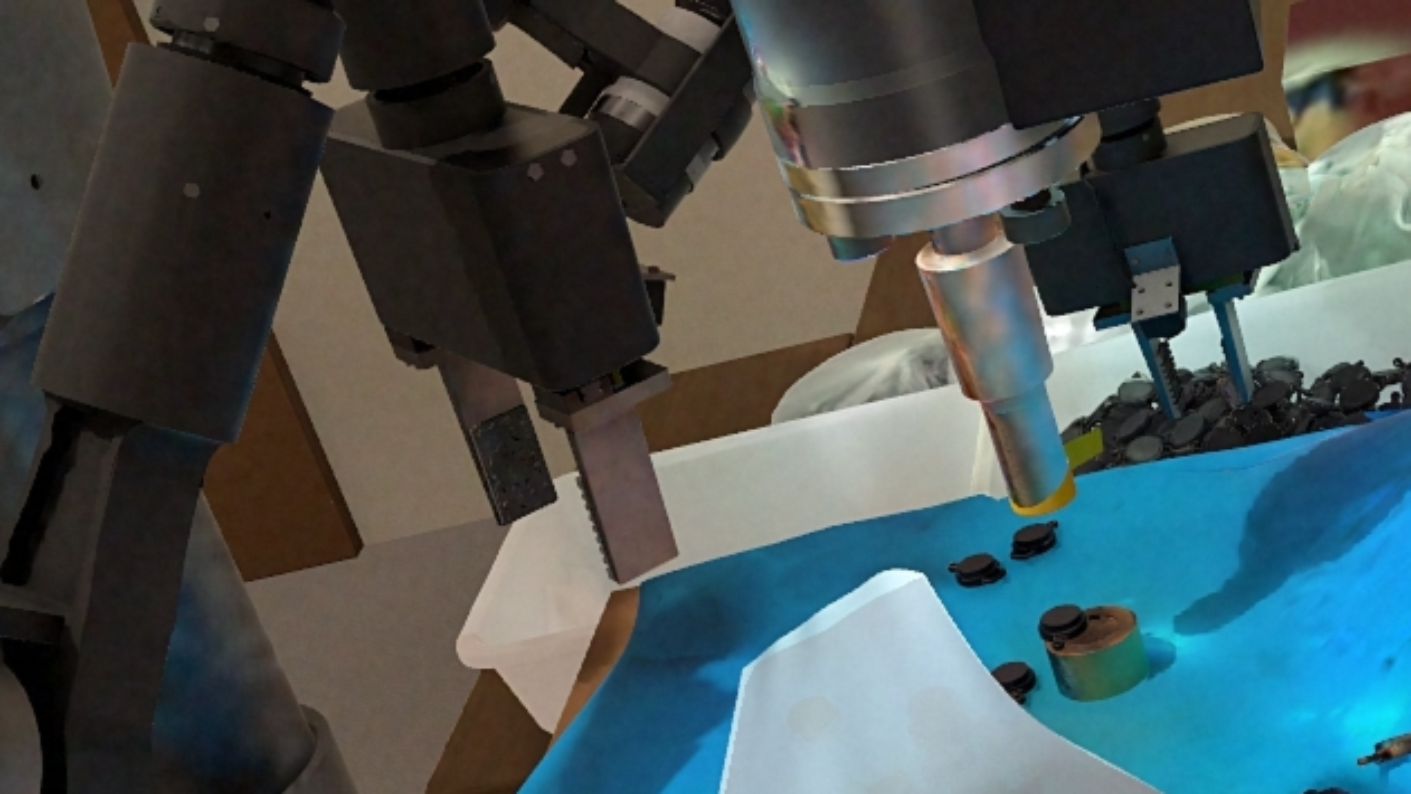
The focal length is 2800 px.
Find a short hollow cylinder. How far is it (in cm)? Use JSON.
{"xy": [1114, 665], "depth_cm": 134.7}
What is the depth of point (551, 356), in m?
0.870
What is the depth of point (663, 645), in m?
1.537
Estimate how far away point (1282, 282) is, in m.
1.857
